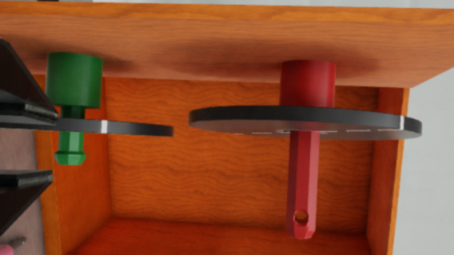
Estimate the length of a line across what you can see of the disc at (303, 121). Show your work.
Physical size ≈ 12.5 cm
Edge pixels: (187, 116), (421, 128)
Size in pixels = sqrt((421 - 187)^2 + (128 - 116)^2) = 234 px
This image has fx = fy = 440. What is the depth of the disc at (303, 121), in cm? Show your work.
Distance from the camera = focal length * physical size / size in pixels = 440 * 12.5 / 234 = 23.5 cm
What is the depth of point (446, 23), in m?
0.170
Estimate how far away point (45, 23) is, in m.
0.201
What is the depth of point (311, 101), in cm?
25.5
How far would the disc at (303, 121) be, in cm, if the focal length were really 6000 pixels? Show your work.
Distance from the camera = focal length * physical size / size in pixels = 6000 * 12.5 / 234 = 320.5 cm
